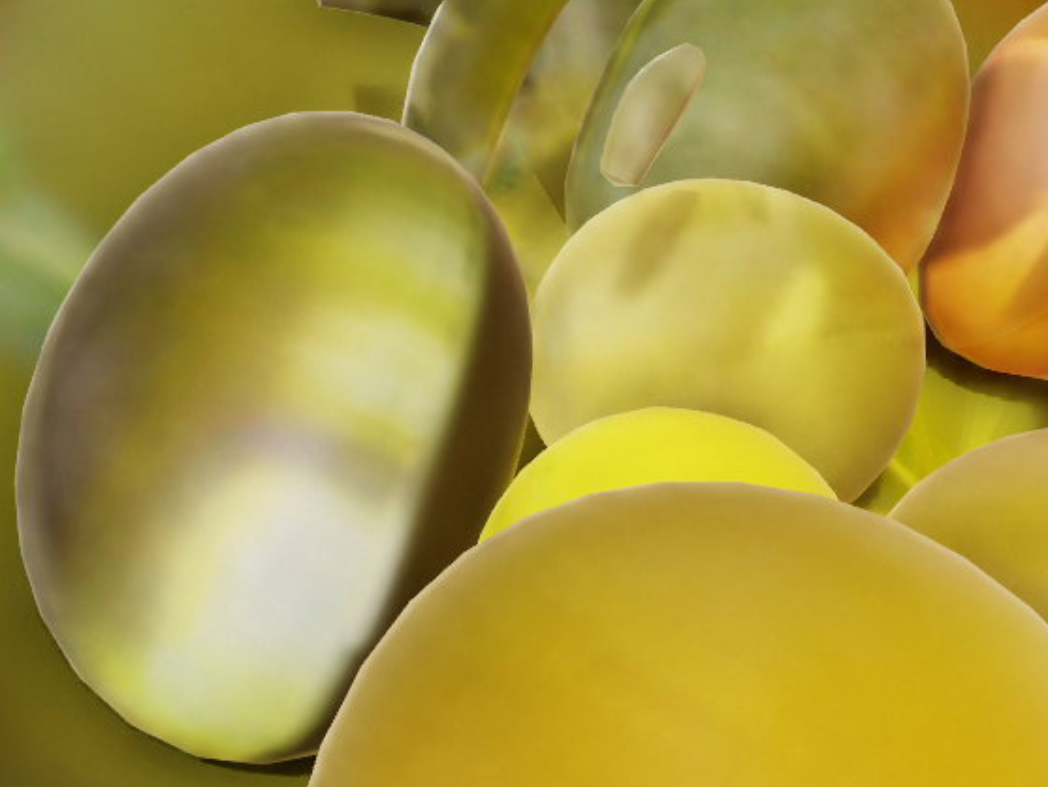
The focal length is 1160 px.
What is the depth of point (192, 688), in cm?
11.4
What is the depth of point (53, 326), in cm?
13.5
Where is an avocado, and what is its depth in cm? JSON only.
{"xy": [181, 520], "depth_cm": 11.5}
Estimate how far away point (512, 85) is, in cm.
17.1
